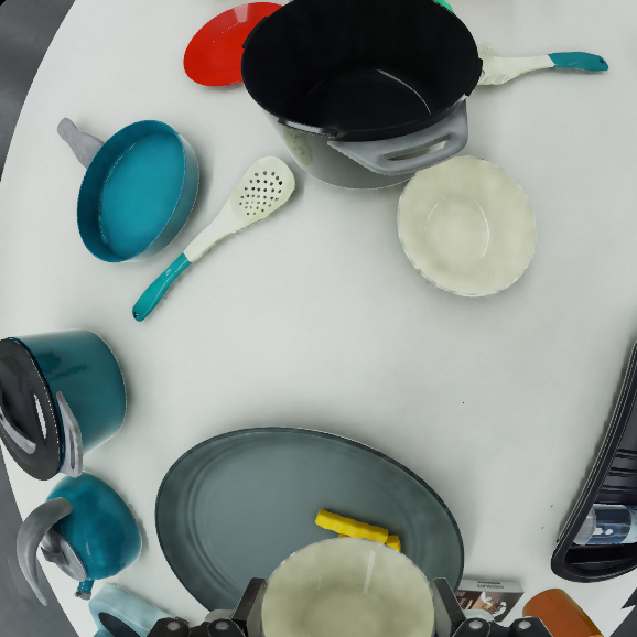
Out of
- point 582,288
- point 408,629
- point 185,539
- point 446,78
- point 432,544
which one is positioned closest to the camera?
point 408,629

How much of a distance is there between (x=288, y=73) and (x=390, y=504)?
308 mm

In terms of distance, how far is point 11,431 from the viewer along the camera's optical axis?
169 millimetres

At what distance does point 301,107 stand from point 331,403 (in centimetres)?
21.2

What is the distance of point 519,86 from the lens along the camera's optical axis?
0.189 m

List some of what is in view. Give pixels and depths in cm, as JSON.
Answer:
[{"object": "black pot", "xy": [348, 112], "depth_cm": 20.7}, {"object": "teal kettle", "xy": [88, 495], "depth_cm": 24.7}, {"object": "water bottle", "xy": [622, 522], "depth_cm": 16.0}, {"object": "skimmer", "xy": [233, 216], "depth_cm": 22.7}, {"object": "cream bowl", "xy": [363, 589], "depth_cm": 14.3}, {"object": "teal frying pan", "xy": [118, 183], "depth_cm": 24.6}]

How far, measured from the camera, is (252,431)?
200mm

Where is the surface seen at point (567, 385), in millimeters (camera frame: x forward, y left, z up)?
(199, -181, -44)

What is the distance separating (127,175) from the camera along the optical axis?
0.244 metres

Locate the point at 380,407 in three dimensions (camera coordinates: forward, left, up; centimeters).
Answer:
(22.4, -4.2, -6.0)

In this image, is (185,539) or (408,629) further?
(185,539)

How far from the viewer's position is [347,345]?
22.5 cm

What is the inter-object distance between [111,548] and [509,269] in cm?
40.1

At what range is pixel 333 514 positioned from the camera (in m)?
0.226

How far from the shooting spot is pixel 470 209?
0.200m

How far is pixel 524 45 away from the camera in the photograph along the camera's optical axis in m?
0.183

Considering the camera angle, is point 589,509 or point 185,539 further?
point 185,539

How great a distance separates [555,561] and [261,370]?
0.287 meters
